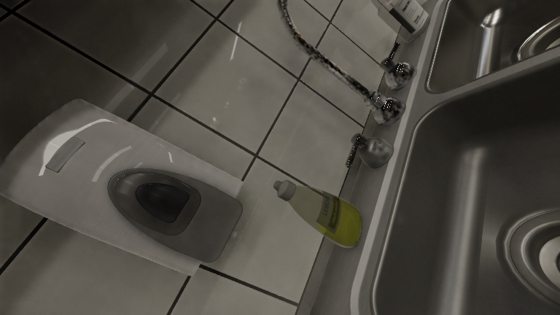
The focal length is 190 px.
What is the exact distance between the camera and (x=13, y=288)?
0.232 meters

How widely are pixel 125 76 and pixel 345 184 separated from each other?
1.480ft

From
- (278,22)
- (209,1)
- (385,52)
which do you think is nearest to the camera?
(209,1)

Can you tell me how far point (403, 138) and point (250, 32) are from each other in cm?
37.2

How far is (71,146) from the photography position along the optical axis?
202mm

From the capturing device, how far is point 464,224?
306 millimetres

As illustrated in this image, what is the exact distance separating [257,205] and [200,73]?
26.4 cm

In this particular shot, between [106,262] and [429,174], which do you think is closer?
[106,262]

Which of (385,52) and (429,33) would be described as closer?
(429,33)

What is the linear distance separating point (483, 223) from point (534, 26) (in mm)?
421

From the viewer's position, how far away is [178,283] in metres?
0.291

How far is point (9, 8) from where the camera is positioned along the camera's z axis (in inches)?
10.73

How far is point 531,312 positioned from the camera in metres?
0.218

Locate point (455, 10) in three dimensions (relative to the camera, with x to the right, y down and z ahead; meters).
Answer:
(0.415, -0.348, 0.456)

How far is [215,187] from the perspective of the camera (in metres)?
0.246

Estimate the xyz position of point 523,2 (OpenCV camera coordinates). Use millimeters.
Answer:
(530, -337, 419)

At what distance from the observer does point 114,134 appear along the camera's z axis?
220 mm
